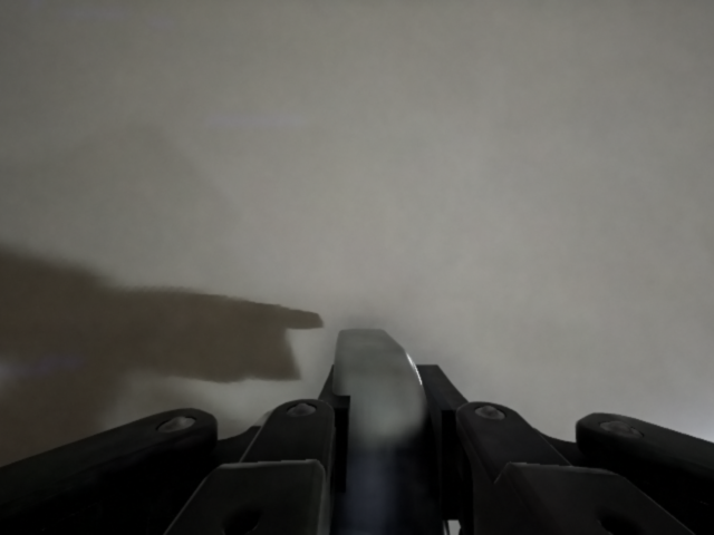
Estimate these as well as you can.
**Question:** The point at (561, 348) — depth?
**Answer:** 12.9 centimetres

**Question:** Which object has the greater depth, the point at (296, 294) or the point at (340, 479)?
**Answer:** The point at (296, 294)

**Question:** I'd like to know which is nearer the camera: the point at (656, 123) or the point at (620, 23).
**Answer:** The point at (656, 123)

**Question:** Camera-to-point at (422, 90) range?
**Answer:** 17.3 centimetres

